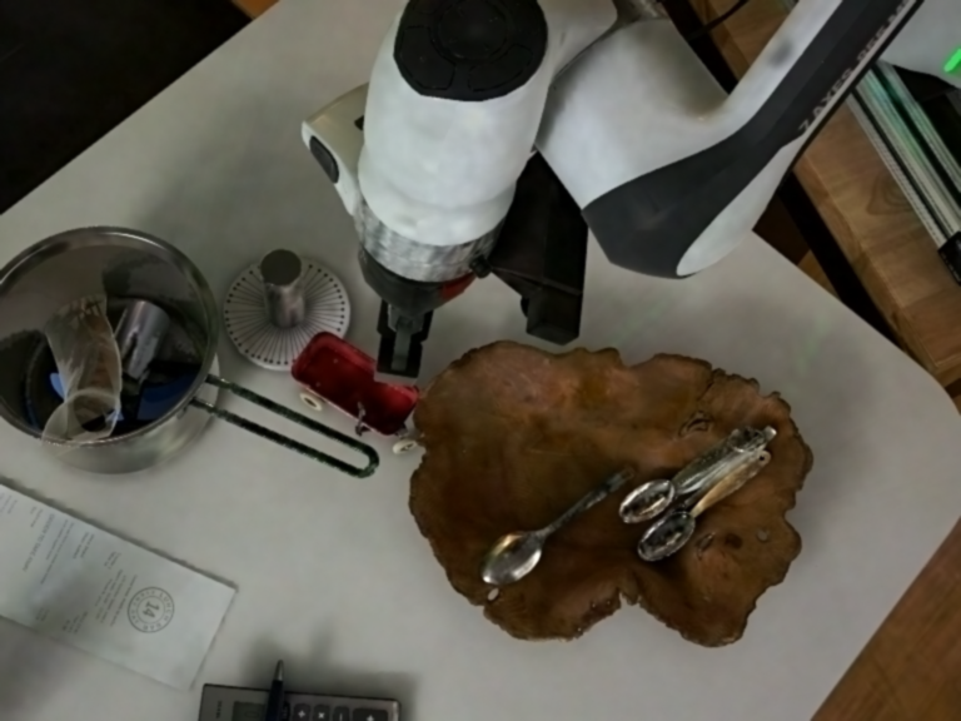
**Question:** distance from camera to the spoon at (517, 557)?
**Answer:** 86.6 cm

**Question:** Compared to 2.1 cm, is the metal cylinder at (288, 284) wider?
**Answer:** yes

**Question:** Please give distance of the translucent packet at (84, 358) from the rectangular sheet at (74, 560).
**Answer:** 15.2 cm

